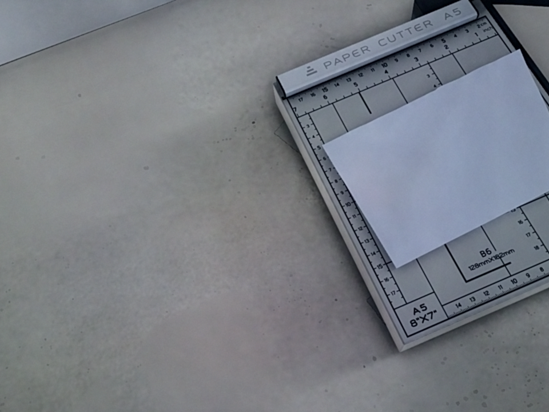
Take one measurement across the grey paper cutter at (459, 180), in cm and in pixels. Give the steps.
Actual size ~ 22.1 cm
Edges: (378, 33), (524, 298)
Size in the image = sqrt((524 - 378)**2 + (298 - 33)**2) = 303 px
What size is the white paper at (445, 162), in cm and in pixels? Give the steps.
Actual size ~ 15.4 cm
Edges: (359, 206), (548, 112)
Size in the image = sqrt((548 - 359)**2 + (206 - 112)**2) = 211 px
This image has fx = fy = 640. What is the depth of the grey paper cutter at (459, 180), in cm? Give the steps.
Depth = focal length * actual size / size in the image = 640 * 22.1 / 303 = 46.7 cm
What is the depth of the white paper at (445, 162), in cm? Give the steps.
Depth = focal length * actual size / size in the image = 640 * 15.4 / 211 = 46.7 cm
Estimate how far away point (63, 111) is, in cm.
55.1
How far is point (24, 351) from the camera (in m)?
0.476
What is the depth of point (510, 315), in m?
0.445
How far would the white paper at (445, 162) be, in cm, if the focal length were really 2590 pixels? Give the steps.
Depth = focal length * actual size / size in the image = 2590 * 15.4 / 211 = 189.0 cm
